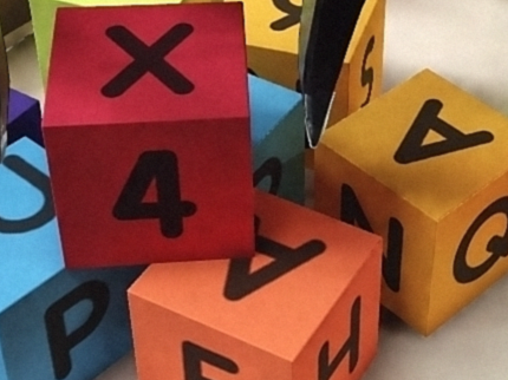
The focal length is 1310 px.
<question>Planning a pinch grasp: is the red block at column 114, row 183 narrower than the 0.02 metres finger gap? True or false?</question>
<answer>False</answer>
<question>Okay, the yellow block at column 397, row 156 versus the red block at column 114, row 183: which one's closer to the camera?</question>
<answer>red block</answer>
